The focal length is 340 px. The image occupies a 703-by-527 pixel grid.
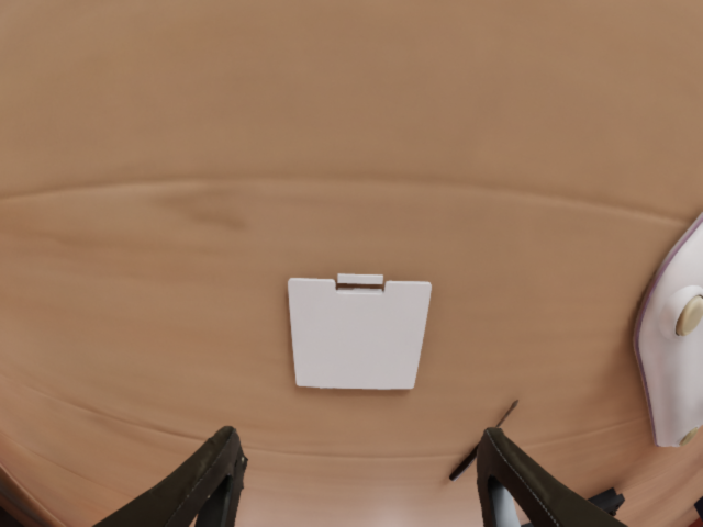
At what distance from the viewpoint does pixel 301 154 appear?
0.116 metres

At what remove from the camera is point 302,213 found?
0.125 m

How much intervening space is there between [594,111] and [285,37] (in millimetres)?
125

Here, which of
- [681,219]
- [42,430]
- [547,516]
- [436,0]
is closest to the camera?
[547,516]

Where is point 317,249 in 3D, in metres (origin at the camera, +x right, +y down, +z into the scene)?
(-0.013, -0.005, 0.131)

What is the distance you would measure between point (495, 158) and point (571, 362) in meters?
0.127

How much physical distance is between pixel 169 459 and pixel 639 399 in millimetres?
373

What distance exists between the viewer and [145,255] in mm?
133

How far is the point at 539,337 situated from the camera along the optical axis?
149mm

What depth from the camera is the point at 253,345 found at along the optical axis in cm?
15.2

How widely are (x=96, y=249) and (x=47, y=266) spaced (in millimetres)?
49

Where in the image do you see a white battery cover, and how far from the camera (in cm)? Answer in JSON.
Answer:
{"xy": [368, 322], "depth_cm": 14.2}

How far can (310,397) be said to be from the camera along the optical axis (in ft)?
0.545

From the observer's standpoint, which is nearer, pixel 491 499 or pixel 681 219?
pixel 491 499

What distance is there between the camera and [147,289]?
0.140 metres

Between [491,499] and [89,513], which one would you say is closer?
[491,499]

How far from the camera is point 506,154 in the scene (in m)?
0.114

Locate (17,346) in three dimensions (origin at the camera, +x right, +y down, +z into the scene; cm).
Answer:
(-26.8, 6.7, 16.8)
